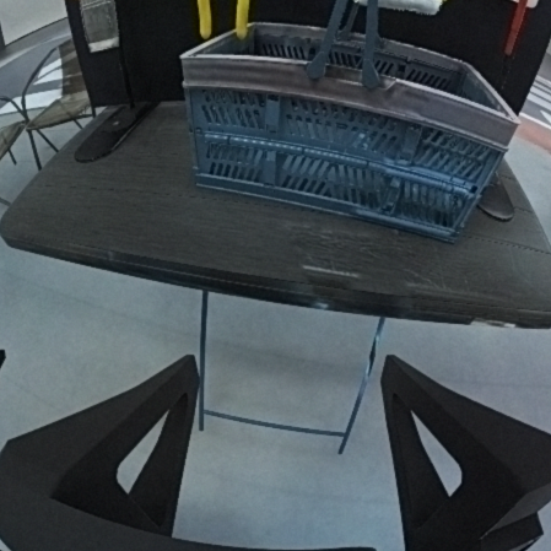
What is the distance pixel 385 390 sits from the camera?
10.5 cm

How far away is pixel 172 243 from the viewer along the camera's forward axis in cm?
28.8

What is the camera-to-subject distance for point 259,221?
307 mm

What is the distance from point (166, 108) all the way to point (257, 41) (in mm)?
207

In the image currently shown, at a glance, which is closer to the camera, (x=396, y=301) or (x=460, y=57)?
(x=396, y=301)

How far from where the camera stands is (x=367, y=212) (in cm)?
30.2

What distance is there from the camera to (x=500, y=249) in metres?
0.298

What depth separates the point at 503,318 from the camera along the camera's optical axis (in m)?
0.251

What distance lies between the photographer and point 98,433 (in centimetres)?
5.2

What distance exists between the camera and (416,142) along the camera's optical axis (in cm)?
22.5

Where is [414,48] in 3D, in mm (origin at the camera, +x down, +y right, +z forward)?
(-283, 175, 290)

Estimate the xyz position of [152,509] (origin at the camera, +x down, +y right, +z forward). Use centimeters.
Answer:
(7.4, -3.8, 7.3)

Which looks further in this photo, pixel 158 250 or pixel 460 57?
pixel 460 57

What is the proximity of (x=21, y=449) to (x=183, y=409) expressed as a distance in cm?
6.3

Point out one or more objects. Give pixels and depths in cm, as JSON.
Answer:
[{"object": "blue basket", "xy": [322, 145], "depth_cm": 25.9}]

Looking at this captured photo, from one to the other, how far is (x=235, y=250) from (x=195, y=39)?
0.357 m

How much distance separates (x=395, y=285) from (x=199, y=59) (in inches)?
10.32

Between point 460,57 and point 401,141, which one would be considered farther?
point 460,57
